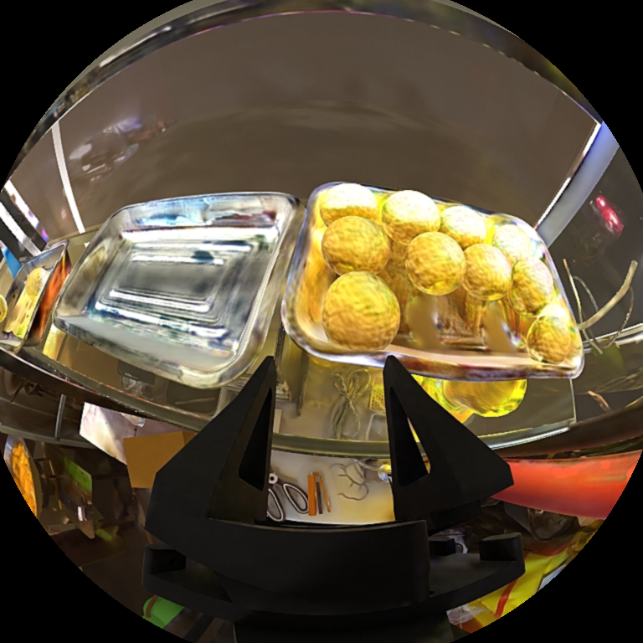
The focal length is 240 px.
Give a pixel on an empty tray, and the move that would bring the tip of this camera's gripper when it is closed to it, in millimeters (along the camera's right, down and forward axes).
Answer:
[142, 300], offset (-195, -43, 89)

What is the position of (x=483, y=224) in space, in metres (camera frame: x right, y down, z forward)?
(0.157, -0.094, 0.181)

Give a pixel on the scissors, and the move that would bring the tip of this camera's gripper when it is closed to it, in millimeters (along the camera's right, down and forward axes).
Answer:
[272, 480], offset (-108, 314, 305)

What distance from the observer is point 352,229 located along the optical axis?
6.43 inches

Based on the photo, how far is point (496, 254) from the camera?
159 mm

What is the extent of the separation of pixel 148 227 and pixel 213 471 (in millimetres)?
325

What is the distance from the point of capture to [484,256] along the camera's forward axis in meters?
0.16

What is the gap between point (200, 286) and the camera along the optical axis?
0.21 meters

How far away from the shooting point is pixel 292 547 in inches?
1.37

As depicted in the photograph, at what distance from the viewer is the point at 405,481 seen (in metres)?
0.09

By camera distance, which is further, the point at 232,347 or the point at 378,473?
the point at 378,473

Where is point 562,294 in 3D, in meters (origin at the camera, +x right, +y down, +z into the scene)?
(0.261, -0.030, 0.163)

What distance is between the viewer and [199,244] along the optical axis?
0.23 meters

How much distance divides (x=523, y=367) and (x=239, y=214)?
0.29 metres

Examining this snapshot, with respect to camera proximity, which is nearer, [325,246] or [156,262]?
[325,246]

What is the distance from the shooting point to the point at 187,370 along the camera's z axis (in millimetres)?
134

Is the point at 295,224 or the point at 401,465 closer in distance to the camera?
the point at 401,465

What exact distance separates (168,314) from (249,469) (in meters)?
0.17

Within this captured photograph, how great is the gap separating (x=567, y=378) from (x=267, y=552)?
24.5cm

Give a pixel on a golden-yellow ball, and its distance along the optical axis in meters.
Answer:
(373, 319), 0.138 meters
